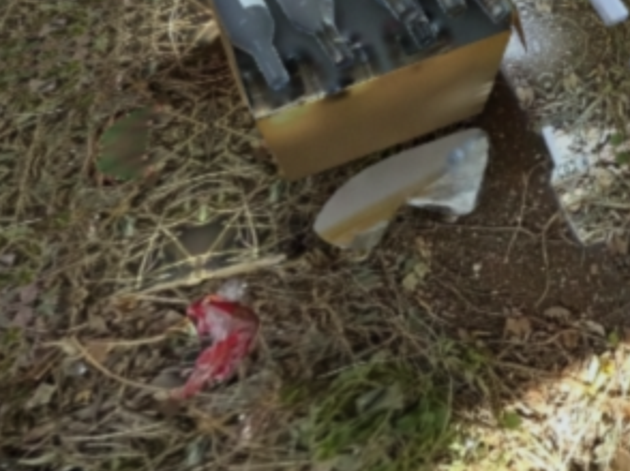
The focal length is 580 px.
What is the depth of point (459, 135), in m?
1.058
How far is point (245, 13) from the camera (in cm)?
81.6
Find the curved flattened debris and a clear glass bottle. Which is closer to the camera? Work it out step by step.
Curved flattened debris: pixel (369, 202), depth ~ 105.5 cm
Clear glass bottle: pixel (238, 24), depth ~ 81.7 cm
Compare the depths: 81.7 < 105.5
Closer: clear glass bottle
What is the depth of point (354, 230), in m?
1.044
